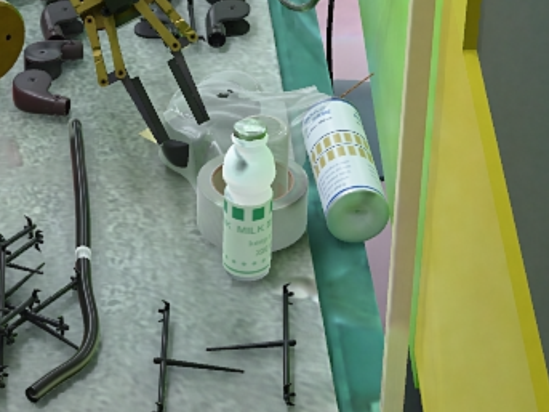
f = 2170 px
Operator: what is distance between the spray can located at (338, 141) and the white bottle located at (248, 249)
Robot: Approximately 0.2 meters.
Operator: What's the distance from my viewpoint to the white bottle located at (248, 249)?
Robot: Approximately 2.0 meters.
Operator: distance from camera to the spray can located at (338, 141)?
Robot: Approximately 2.1 meters.
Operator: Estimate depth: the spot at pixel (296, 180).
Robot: Approximately 2.1 meters.
